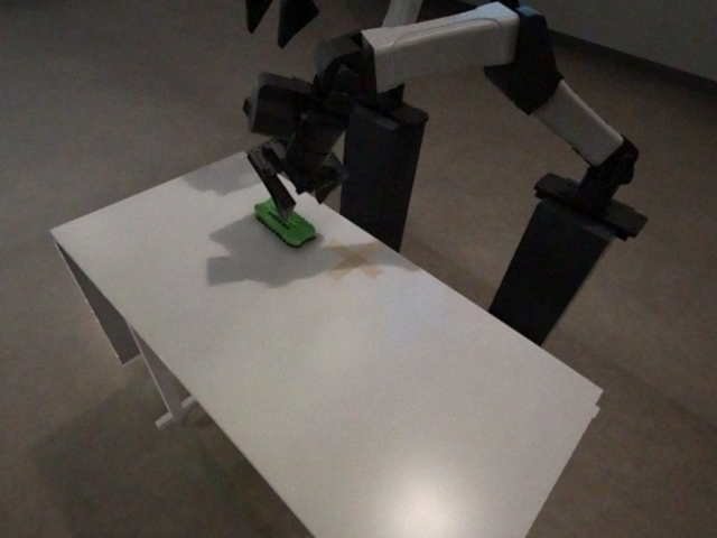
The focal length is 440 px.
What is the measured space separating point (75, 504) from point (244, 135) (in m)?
1.877

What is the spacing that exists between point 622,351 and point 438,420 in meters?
1.345

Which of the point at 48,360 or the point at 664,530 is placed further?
the point at 48,360

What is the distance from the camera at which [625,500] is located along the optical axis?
122.1cm

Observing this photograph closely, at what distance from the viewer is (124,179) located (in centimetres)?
205.2

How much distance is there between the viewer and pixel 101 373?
1.358 metres

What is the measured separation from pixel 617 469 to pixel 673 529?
17.9cm

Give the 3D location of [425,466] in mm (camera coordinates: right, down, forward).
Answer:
(77, 230, 510)

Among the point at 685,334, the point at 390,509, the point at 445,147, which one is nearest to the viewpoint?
the point at 390,509

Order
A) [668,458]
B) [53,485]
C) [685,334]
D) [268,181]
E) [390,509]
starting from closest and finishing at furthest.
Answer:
[390,509], [268,181], [53,485], [668,458], [685,334]

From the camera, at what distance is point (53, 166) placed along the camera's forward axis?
6.821ft

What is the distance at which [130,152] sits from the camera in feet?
7.251

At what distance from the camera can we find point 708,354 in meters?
1.608

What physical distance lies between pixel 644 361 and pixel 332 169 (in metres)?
1.470

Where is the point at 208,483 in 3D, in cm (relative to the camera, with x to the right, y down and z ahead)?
(-39.6, 56.8, 116.3)

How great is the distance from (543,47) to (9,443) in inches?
60.51

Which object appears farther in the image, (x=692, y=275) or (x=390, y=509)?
(x=692, y=275)

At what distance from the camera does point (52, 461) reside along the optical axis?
3.839 ft

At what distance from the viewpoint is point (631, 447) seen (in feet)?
4.367

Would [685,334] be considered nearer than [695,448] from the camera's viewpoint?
No

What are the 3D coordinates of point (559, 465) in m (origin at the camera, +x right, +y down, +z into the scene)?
(0.240, 0.235, 0.524)

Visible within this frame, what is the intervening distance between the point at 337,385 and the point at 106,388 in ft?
3.511

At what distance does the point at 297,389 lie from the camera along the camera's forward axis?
56.5 centimetres
